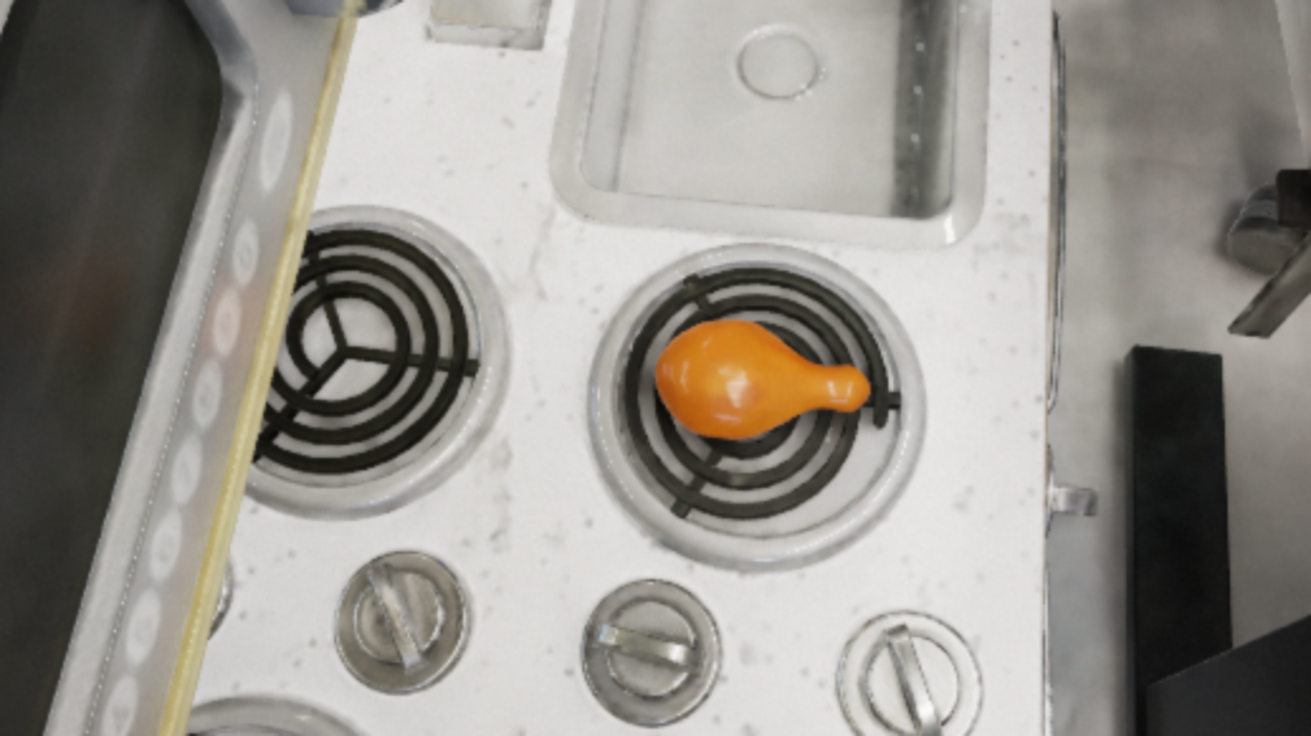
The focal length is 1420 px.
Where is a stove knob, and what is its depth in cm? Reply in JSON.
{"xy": [919, 671], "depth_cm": 50.1}
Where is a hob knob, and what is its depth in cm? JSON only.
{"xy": [656, 641], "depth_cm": 51.1}
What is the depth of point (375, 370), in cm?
57.5
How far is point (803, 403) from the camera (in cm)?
53.1
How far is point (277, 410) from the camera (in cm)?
56.0
